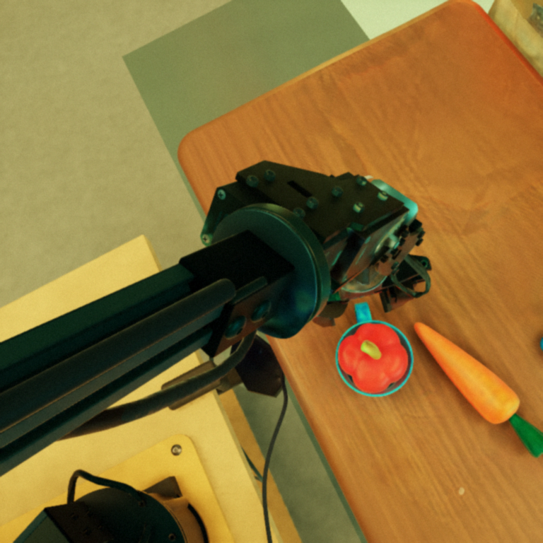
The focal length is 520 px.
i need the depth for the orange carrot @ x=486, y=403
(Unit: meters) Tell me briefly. The camera sees the orange carrot @ x=486, y=403 at a depth of 0.377 meters.
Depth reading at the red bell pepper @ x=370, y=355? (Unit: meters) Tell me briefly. Looking through the camera, the red bell pepper @ x=370, y=355 is about 0.368 meters away.
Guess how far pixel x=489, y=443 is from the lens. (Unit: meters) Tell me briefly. In this image, the depth of pixel x=489, y=443 is roughly 0.392 meters.
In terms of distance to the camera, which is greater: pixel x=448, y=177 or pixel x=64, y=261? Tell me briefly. Between pixel x=448, y=177 and pixel x=64, y=261, the greater distance from the camera belongs to pixel x=64, y=261.
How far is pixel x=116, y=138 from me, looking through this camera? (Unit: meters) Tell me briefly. The camera is separated from pixel x=116, y=138 by 1.389 meters.
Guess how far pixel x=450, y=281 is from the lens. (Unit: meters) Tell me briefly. The range from the camera to pixel x=450, y=281 is 0.434 meters.
